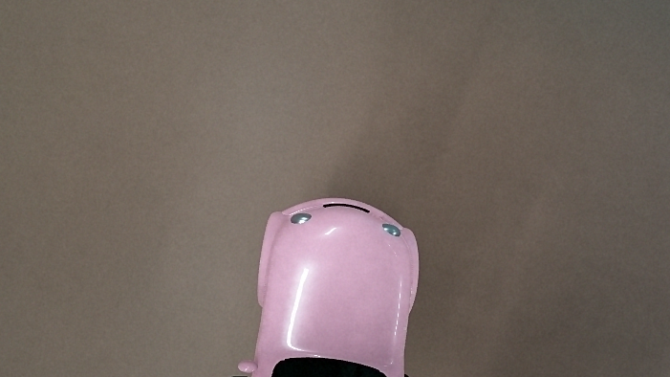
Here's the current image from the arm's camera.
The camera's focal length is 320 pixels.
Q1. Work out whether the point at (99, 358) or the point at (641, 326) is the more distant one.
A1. point at (641, 326)

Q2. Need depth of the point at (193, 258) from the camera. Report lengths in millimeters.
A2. 212

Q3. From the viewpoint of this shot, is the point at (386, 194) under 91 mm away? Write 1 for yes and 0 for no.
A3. 0

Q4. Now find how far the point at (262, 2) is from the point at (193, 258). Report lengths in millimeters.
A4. 176

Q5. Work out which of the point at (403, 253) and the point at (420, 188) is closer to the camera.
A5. point at (403, 253)

